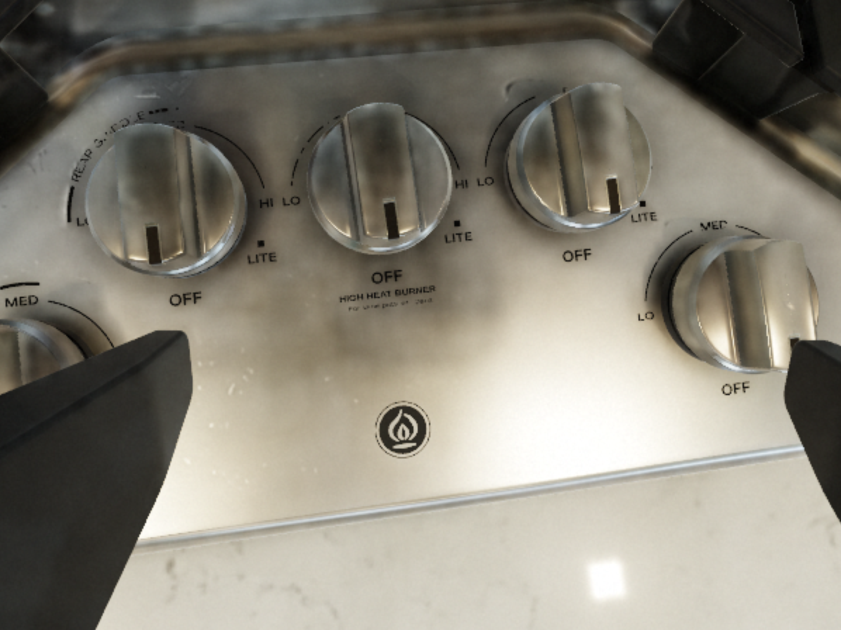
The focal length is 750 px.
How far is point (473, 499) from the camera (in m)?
0.24
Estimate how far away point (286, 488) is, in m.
0.23
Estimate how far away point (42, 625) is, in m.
0.07
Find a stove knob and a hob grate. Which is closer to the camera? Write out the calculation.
Stove knob: at (404, 191), depth ≈ 20.3 cm
Hob grate: at (834, 24), depth ≈ 23.1 cm
Depths: 20.3 < 23.1
Closer to the camera: stove knob
